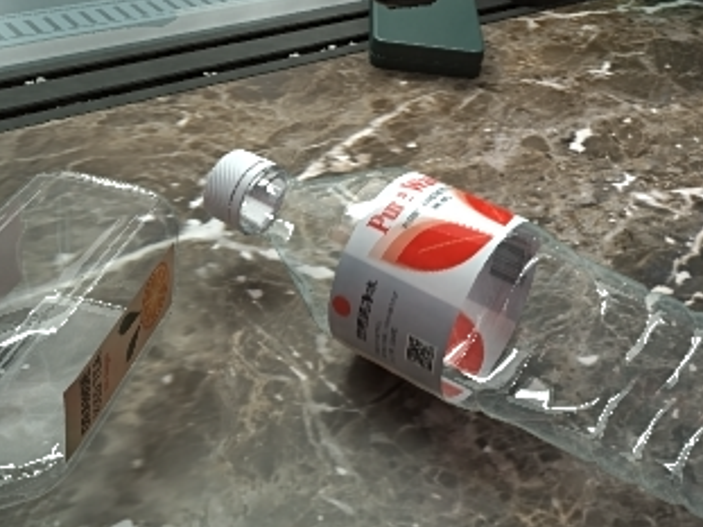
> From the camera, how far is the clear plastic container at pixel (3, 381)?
27.8 centimetres
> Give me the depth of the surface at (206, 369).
36.5 centimetres
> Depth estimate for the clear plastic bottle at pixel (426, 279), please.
32.8 centimetres
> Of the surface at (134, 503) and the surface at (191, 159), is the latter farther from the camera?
yes
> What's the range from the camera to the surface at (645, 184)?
50.4 centimetres
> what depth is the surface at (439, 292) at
32.5 centimetres
